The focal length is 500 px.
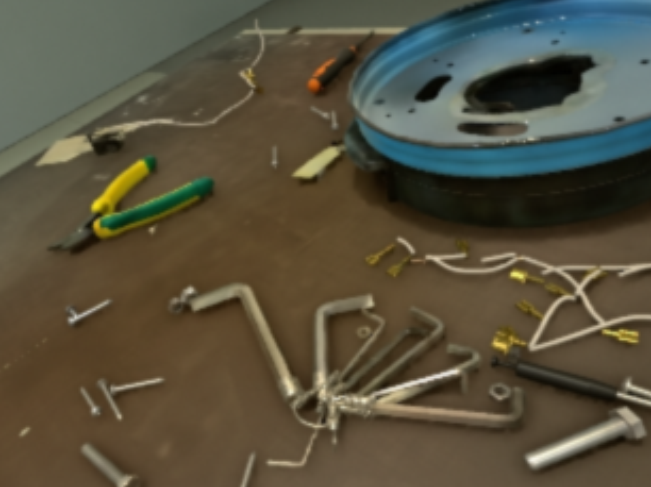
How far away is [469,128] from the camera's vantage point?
0.484m

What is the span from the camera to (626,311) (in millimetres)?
313

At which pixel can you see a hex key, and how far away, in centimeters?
(322,334), 31.8 centimeters

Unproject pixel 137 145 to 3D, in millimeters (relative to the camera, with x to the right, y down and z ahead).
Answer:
(-248, -126, 608)

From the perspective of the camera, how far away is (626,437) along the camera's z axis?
25.8 centimetres

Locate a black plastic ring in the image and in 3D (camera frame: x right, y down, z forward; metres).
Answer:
(409, 188), at (0.053, -0.039, 0.396)

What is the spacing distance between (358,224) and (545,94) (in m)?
0.213

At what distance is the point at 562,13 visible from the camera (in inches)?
19.21

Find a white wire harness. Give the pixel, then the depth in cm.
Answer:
(592, 273), 32.7 cm

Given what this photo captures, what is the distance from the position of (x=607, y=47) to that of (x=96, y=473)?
464 mm

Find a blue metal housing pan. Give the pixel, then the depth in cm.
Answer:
(635,5), 45.8 cm

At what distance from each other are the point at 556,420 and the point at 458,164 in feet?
0.510

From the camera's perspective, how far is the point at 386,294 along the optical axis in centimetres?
34.9

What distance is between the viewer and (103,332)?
0.355 m

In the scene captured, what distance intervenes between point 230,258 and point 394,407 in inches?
7.43

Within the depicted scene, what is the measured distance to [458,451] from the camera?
0.261 metres

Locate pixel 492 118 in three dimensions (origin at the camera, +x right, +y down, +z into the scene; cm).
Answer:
(10.6, -8.6, 39.4)

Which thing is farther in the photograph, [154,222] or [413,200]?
[154,222]

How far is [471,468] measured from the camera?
0.832 feet
